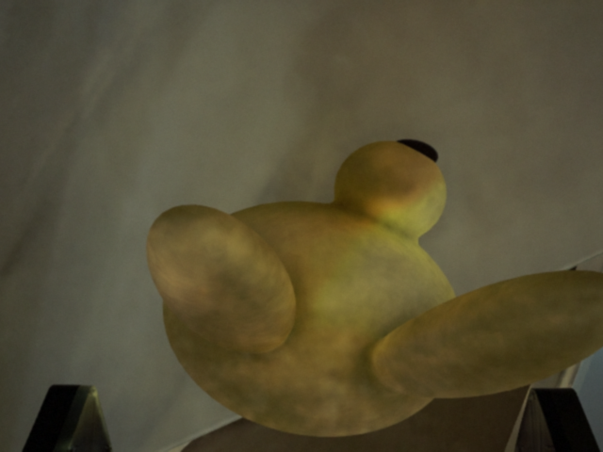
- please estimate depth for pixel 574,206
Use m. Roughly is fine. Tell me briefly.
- Around 0.20 meters.
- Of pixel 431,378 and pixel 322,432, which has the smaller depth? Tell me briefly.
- I'd say pixel 431,378.
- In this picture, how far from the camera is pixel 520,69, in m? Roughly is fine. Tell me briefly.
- The camera is 0.21 meters from pixel 520,69.
